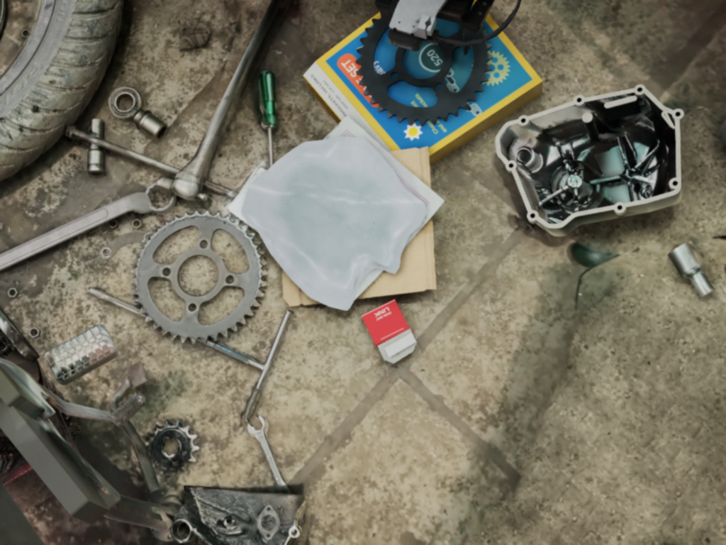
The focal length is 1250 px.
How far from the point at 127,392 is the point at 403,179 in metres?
0.480

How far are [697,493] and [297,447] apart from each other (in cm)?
53.8

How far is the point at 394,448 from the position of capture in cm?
170.7

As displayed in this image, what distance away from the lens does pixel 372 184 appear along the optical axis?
5.651ft

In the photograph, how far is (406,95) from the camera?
1753 mm

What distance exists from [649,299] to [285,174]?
53.3cm

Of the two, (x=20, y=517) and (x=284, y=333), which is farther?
(x=284, y=333)

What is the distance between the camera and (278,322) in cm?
176.0

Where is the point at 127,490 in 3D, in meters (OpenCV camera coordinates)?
(-0.326, 0.302, 1.738)

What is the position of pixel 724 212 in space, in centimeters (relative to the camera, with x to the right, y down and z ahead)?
(49.5, -8.2, 171.7)

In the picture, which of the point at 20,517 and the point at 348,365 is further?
the point at 348,365

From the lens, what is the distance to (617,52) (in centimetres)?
177.9

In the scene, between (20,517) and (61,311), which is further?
(61,311)

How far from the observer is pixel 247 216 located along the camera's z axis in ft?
5.816

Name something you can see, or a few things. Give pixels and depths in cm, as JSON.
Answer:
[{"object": "white sheet", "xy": [332, 240], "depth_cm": 172.9}, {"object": "silver ring spanner", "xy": [138, 204], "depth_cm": 178.7}, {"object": "engine cover", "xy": [622, 157], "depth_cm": 171.6}, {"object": "black sprocket", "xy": [378, 86], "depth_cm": 175.6}, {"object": "blue kit box", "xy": [342, 82], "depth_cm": 177.3}, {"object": "silver socket", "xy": [692, 265], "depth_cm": 167.1}]

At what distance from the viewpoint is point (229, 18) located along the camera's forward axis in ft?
6.099

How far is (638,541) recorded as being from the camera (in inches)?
64.81

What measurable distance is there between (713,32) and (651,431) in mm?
570
